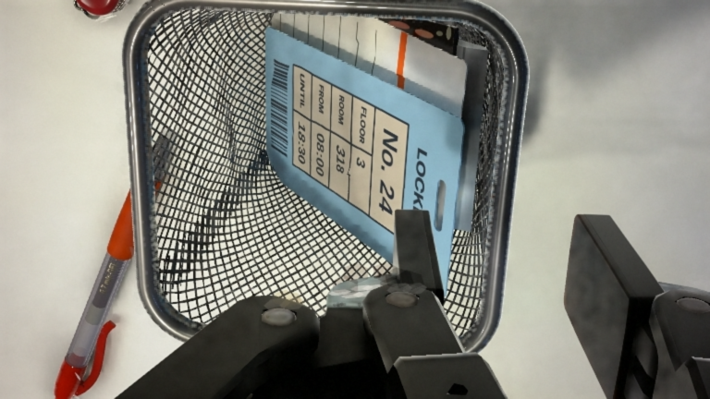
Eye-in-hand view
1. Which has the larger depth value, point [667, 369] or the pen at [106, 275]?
pen at [106, 275]
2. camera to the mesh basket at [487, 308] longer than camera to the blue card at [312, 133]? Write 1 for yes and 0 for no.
0
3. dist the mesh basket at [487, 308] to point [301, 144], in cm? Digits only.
10.4
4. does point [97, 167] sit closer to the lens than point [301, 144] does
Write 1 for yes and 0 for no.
0
